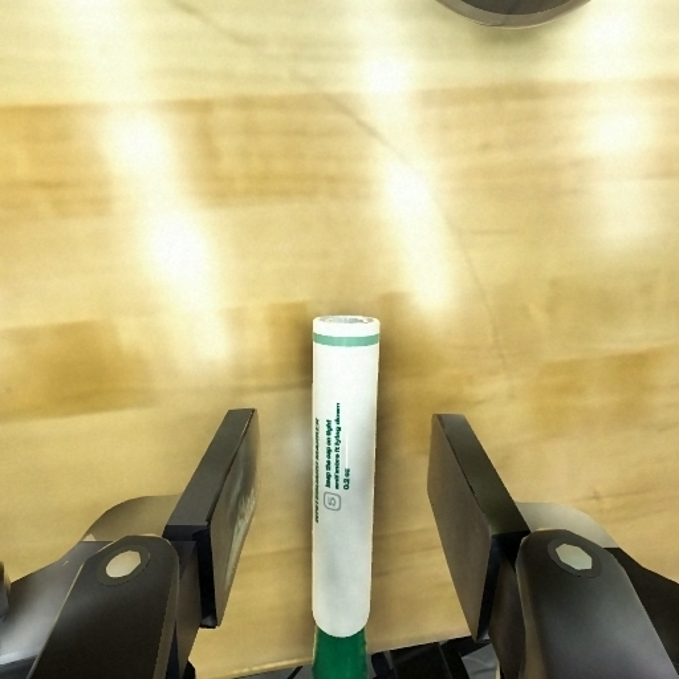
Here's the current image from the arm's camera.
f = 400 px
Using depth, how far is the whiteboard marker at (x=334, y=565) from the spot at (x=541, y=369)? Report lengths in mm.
85 millimeters.
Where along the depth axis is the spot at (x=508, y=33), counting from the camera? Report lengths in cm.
10.4 centimeters.
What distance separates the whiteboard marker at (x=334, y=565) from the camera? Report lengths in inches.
4.3 inches.
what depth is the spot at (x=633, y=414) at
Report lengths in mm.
132 millimeters.
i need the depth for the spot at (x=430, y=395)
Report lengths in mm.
122 millimeters.
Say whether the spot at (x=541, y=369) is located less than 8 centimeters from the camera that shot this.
No.
